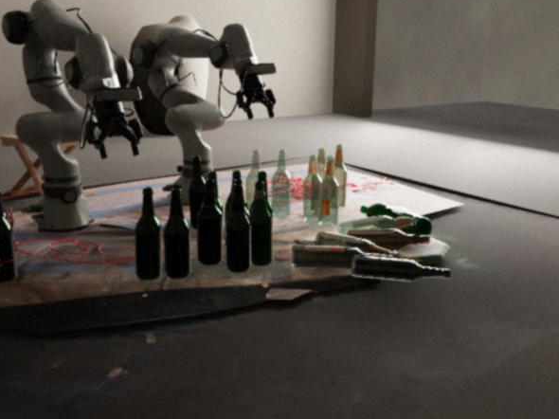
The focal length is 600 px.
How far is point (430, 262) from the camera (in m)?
1.886
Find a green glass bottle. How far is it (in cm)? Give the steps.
Location: (148, 223)
Endpoints: (148, 186), (148, 280)
Span in the image = 280 - 186 = 94 px
Real span ≈ 26.3 cm
Distance = focal length * real span / span in the image = 600 * 26.3 / 94 = 167.9 cm
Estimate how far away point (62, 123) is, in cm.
194.4
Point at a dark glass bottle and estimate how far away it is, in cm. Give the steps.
Location: (386, 269)
Endpoints: (351, 265), (449, 273)
Span in the image = sqrt((449 - 351)^2 + (273 - 265)^2) = 98 px
Real span ≈ 27.9 cm
Distance = focal length * real span / span in the image = 600 * 27.9 / 98 = 170.8 cm
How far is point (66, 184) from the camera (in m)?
1.992
